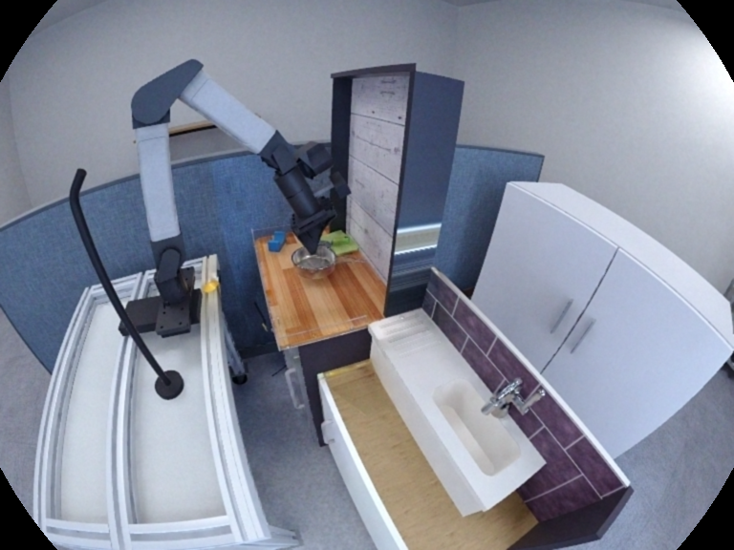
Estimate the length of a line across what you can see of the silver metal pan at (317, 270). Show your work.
Actual size ≈ 16.0 cm
Opposite edges: (293, 263), (365, 259)
Size in the image = √((365 − 293)² + (263 − 259)²) = 72 px
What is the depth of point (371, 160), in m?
0.561
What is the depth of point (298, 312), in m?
0.536
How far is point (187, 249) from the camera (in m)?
0.739
